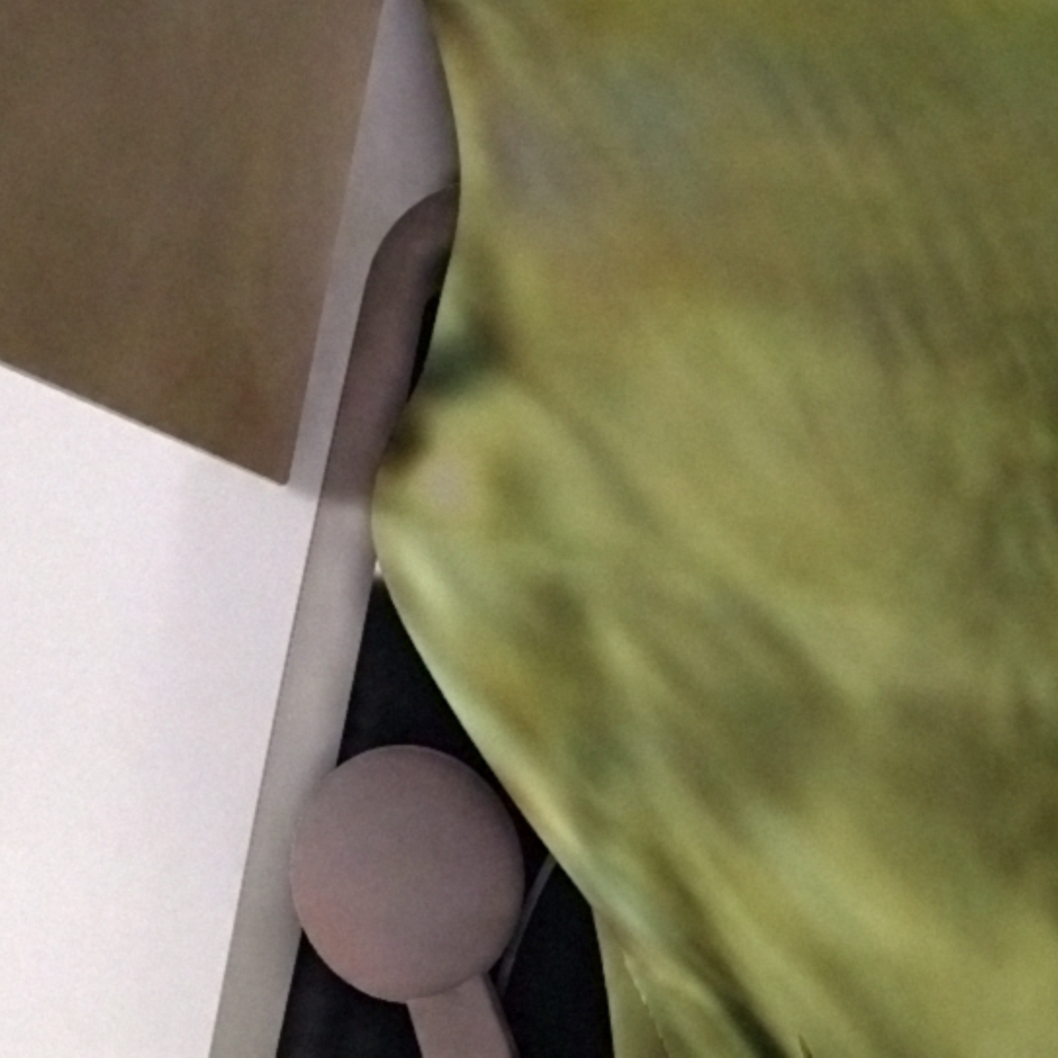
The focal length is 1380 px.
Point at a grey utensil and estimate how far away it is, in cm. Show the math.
Location: (423, 856)
Endpoints: (407, 745), (407, 1005)
Span in the image = 1005 − 745 = 260 px
Physical span ≈ 2.6 cm
Depth = focal length × physical span ÷ span in the image = 1380 × 2.6 ÷ 260 = 13.8 cm
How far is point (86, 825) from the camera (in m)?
0.152
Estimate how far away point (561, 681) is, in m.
0.144
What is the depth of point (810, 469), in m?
0.134
